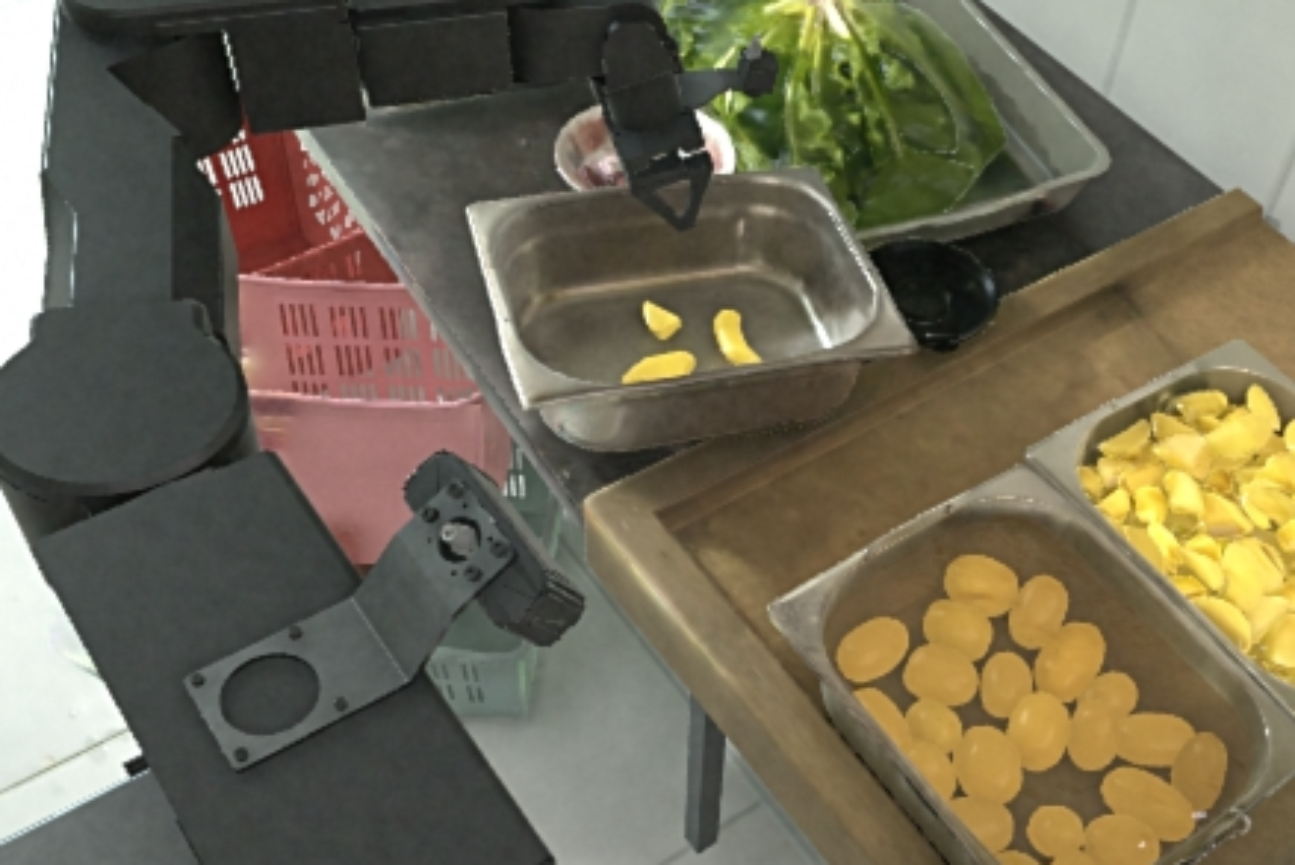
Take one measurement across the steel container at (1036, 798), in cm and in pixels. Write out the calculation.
Physical size ≈ 25.9 cm
Edges: (902, 805), (1160, 590)
Size in pixels = sqrt((1160 - 902)^2 + (805 - 590)^2) = 336 px
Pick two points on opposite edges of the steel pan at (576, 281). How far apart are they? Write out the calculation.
Physical size ≈ 33.1 cm
Edges: (498, 336), (879, 272)
Size in pixels = sqrt((879 - 498)^2 + (336 - 272)^2) = 386 px
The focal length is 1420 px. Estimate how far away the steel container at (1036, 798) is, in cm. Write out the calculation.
Distance = focal length * physical size / size in pixels = 1420 * 25.9 / 336 = 109.5 cm
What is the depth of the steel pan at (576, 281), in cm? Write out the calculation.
Distance = focal length * physical size / size in pixels = 1420 * 33.1 / 386 = 121.8 cm
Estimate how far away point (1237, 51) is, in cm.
145.3
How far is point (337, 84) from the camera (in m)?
0.942
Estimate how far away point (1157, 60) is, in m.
1.542
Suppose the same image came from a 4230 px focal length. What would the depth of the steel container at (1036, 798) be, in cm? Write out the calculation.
Distance = focal length * physical size / size in pixels = 4230 * 25.9 / 336 = 326.1 cm
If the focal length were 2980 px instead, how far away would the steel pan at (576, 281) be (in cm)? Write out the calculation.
Distance = focal length * physical size / size in pixels = 2980 * 33.1 / 386 = 255.5 cm
